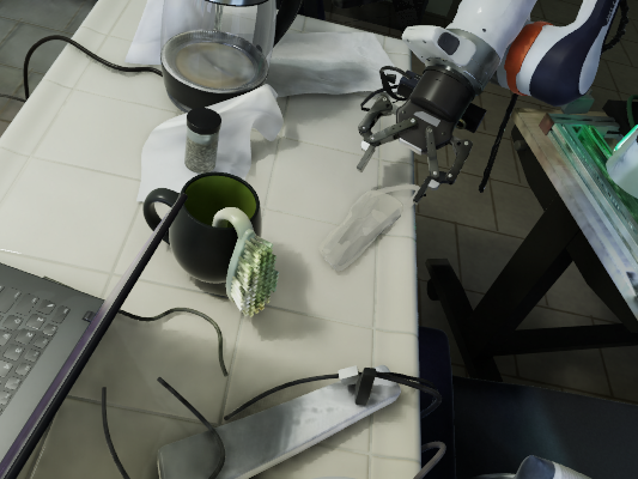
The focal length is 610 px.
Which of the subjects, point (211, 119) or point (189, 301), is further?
point (211, 119)

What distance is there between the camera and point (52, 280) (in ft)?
2.166

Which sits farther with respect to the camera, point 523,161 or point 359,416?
point 523,161

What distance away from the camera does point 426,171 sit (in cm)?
242.8

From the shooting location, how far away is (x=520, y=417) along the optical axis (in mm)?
1280

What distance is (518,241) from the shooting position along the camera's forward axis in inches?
89.80

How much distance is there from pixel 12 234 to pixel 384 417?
46.6cm

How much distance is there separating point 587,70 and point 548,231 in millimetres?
654

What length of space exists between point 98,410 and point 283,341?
0.669 feet

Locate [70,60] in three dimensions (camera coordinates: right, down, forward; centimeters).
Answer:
(-37.6, -27.0, 91.4)

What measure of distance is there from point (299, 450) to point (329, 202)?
0.357 meters

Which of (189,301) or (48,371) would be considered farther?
(189,301)

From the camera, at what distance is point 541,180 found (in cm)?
143.5

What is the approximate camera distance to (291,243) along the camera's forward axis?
778 millimetres

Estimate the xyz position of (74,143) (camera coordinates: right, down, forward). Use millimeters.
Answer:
(-327, -129, 809)

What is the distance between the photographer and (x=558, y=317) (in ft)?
6.806

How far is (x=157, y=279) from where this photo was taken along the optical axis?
0.698 m

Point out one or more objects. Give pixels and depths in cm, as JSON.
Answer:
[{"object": "clear packaged utensils", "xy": [346, 242], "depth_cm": 77.5}, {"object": "small shaker jar", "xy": [204, 163], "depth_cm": 80.6}]
